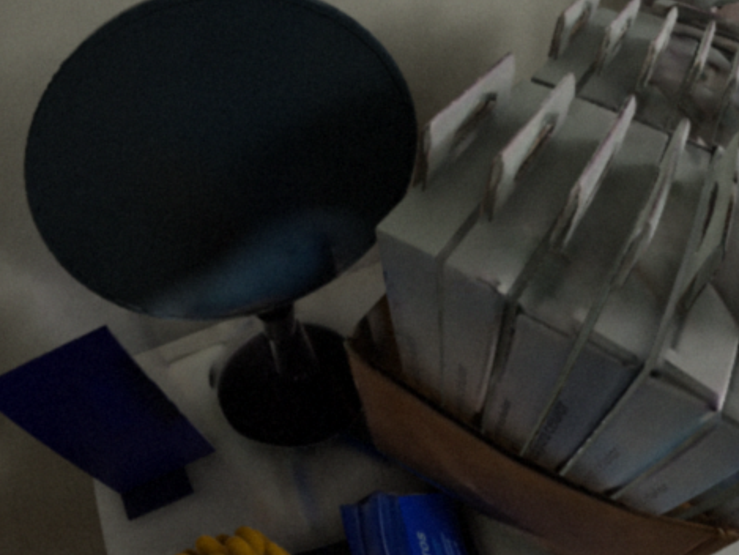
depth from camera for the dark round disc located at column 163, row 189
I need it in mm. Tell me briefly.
I'd estimate 152 mm.
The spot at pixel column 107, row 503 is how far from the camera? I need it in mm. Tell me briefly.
Depth: 258 mm.
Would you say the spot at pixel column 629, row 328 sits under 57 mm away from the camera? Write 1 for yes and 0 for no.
0
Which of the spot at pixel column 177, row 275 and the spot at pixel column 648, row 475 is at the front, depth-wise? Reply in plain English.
The spot at pixel column 648, row 475, by the look of it.
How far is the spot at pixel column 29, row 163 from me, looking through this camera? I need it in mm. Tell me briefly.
126 mm.
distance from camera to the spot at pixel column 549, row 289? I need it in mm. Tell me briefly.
Looks like 108 mm.
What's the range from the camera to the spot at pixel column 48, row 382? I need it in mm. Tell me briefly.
Around 177 mm.
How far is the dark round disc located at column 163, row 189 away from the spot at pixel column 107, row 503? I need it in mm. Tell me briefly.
roughly 212 mm
